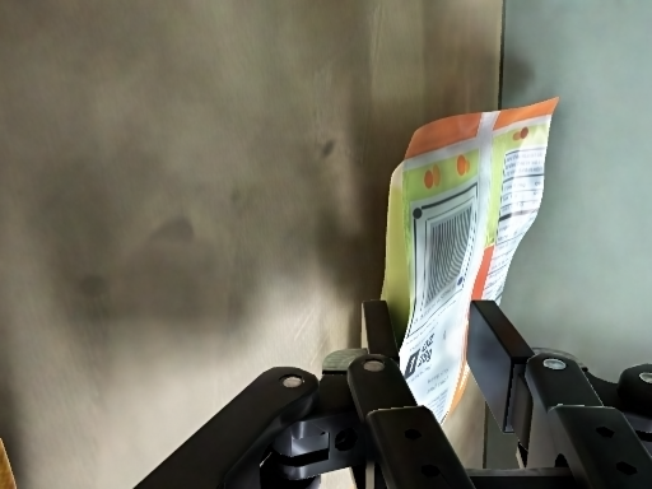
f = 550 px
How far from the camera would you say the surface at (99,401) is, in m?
0.118 meters.

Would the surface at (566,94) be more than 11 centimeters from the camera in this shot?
Yes.

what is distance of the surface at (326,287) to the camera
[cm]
17.6 centimeters.

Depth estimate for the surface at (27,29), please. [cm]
9.3 centimeters.

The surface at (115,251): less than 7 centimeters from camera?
No.

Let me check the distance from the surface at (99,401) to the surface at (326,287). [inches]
3.1 inches.

